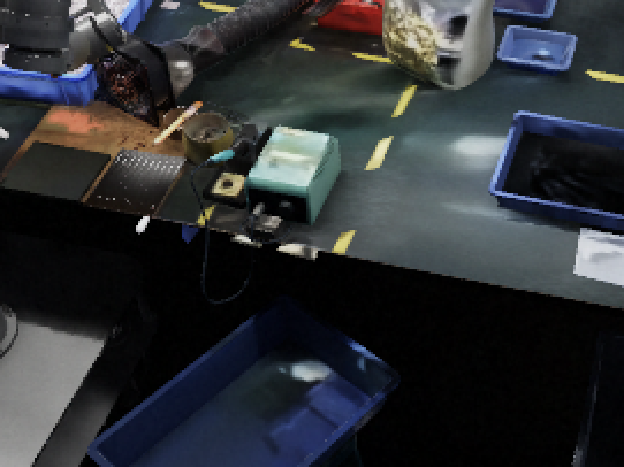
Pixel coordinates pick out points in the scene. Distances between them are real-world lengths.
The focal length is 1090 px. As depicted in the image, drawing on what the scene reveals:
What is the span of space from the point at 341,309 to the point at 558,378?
0.588 m

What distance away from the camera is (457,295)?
2.854 m

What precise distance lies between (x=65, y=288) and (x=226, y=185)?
1.666 feet

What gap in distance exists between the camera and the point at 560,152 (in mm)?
2056

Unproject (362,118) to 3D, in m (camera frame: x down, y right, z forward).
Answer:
(-0.235, 0.105, 2.239)

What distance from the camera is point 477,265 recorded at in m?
1.934

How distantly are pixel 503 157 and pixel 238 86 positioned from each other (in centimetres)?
61.2

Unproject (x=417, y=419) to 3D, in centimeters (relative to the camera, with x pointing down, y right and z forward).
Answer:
(44.1, 25.2, 260.2)

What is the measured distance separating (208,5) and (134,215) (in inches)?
26.33

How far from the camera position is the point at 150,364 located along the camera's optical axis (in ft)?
9.169

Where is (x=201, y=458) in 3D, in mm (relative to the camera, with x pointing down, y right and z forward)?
(404, -191, 2053)

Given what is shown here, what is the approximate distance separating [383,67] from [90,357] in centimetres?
83.6

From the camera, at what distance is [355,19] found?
7.950ft

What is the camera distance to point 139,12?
250.4 centimetres

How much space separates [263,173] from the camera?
201.4 cm

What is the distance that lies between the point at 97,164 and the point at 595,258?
96.0 centimetres

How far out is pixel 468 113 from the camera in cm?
222.5

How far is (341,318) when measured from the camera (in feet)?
9.310
